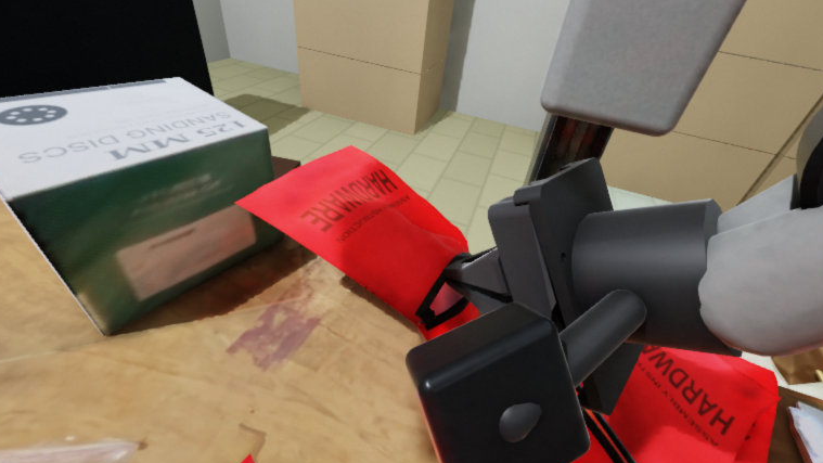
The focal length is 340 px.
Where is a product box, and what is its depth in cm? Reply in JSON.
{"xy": [79, 178], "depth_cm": 21.0}
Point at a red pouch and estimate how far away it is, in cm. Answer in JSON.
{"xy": [377, 229], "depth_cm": 24.9}
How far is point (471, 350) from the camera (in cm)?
9.1
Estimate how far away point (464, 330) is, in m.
0.104
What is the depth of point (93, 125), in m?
0.259
